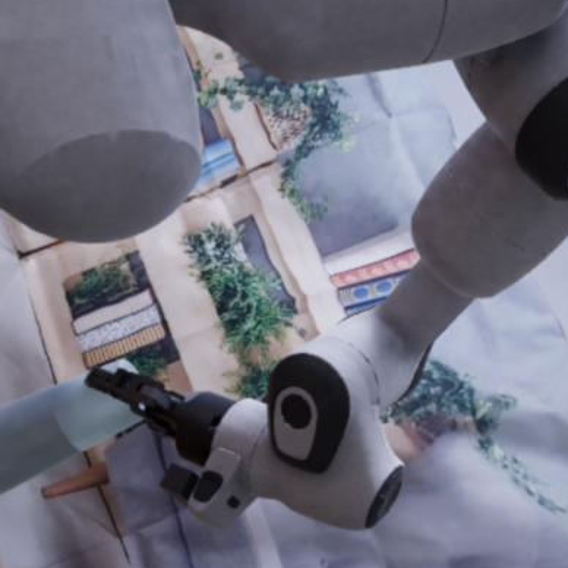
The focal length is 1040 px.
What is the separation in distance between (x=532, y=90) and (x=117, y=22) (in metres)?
0.272

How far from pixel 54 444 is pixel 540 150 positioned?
65.2 cm

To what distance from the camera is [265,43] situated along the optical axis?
56.0 centimetres

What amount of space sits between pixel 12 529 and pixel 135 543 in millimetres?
176

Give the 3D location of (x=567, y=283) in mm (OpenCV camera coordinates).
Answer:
(653, -2, 2371)

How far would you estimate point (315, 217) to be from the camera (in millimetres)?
1663

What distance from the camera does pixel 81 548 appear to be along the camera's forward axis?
1476mm

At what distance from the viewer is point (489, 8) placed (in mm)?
570

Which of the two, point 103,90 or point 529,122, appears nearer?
point 103,90

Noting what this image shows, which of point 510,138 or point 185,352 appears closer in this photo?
point 510,138

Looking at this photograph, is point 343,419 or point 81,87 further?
point 343,419

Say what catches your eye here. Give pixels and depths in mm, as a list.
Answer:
- tall container (35, 448): 1089 mm

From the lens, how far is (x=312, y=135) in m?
1.703

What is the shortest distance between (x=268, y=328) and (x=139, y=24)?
42.35 inches

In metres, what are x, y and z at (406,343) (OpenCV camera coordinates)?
(0.117, 0.057, 0.992)

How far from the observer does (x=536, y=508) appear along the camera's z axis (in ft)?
4.767

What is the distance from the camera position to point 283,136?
1713mm

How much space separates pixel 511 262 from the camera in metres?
0.788
